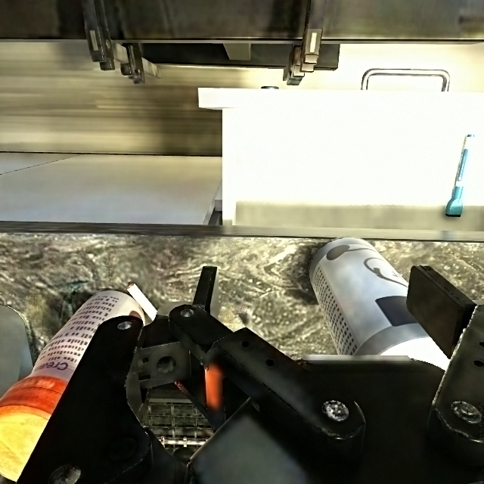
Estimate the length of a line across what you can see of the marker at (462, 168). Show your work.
True size ≈ 9.1 cm
Edges: (456, 198), (471, 134)
Size in pixels = √((471 − 456)² + (198 − 134)²) = 66 px
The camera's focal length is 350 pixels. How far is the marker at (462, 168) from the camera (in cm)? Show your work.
Distance = focal length × true size ÷ size in pixels = 350 × 9.1 ÷ 66 = 48.3 cm
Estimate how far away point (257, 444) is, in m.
0.069
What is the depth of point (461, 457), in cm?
6.4
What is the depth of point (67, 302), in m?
0.395
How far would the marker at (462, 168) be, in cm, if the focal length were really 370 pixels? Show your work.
Distance = focal length × true size ÷ size in pixels = 370 × 9.1 ÷ 66 = 51.0 cm
